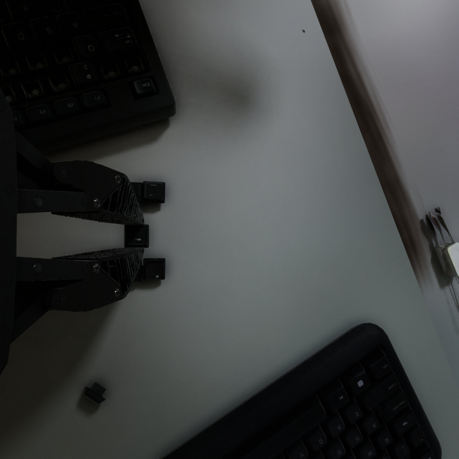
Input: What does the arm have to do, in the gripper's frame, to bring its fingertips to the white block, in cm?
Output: right: 30.6 cm / down: 2.8 cm / forward: 12.9 cm
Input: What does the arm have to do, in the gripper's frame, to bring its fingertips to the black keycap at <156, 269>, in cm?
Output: right: 0.9 cm / down: 2.7 cm / forward: 1.4 cm
